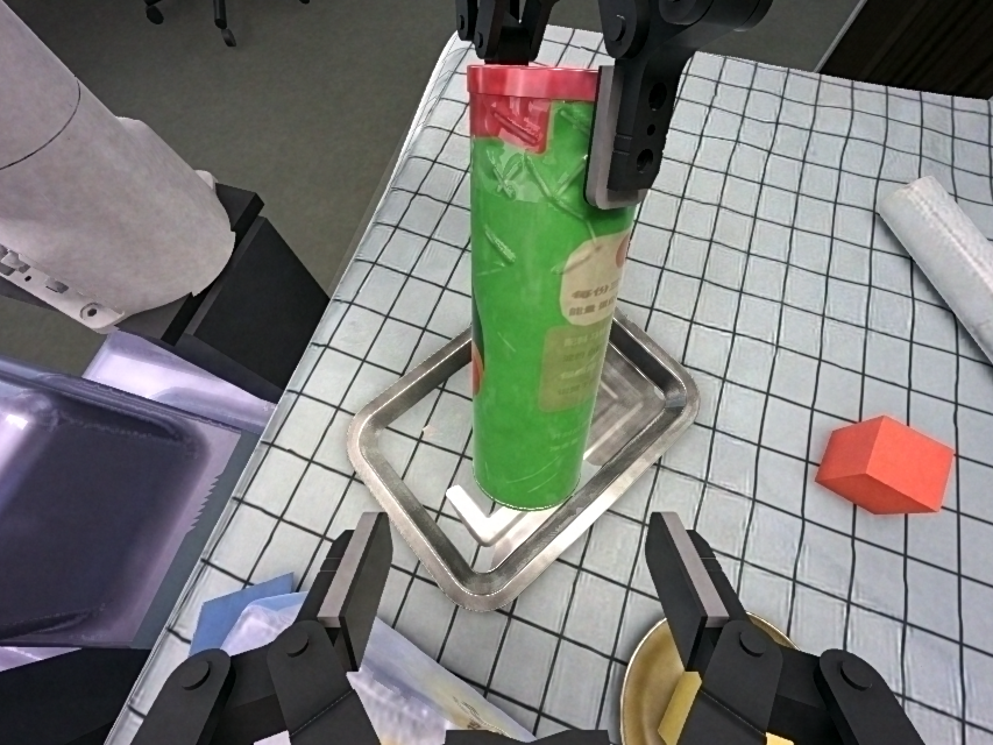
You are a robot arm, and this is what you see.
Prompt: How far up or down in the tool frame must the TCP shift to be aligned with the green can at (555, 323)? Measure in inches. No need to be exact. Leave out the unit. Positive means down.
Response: -2

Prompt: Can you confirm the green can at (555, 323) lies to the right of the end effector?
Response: yes

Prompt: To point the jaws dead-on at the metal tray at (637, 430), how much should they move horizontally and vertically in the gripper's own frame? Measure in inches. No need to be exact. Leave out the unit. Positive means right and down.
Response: (4, 3)

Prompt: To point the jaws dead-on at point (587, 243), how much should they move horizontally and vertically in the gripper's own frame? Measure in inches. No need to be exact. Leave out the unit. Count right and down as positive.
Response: (1, -3)

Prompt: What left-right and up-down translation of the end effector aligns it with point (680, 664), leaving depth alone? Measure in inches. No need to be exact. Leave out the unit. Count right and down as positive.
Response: (5, 8)

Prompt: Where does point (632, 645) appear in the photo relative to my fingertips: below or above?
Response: below

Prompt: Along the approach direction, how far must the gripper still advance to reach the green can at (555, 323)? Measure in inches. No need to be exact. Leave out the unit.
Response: 2

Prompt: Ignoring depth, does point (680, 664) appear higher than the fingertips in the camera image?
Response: no

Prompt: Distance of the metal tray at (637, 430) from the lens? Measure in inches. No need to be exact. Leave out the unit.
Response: 14

